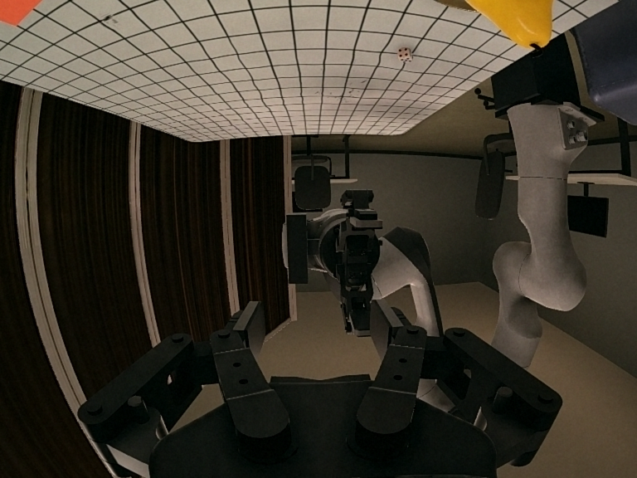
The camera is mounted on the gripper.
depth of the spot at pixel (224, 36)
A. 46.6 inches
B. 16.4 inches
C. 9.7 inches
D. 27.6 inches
C
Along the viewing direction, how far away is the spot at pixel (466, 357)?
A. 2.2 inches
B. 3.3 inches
B
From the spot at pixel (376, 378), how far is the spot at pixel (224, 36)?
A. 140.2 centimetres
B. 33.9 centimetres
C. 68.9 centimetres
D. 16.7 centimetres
B
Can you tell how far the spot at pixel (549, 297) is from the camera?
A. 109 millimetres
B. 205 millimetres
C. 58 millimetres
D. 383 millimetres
D
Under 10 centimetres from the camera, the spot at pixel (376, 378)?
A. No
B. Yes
B
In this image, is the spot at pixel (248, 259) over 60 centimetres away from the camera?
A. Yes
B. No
A
